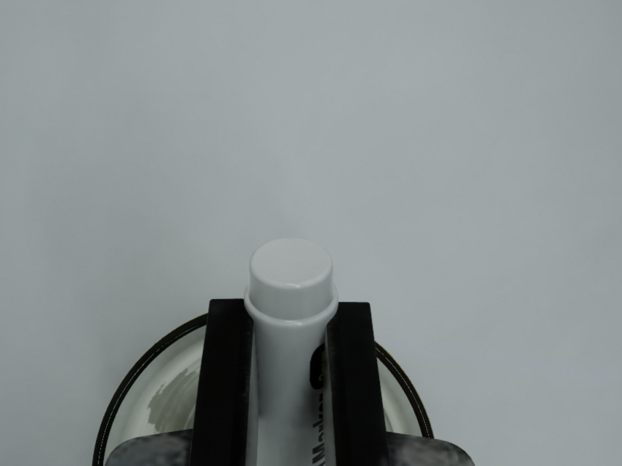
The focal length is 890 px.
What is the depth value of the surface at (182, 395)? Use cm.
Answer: approx. 32.2 cm
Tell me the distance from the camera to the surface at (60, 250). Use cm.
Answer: approx. 34.5 cm
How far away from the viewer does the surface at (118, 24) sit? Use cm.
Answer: approx. 36.5 cm
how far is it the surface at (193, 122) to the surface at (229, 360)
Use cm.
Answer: approx. 24.2 cm
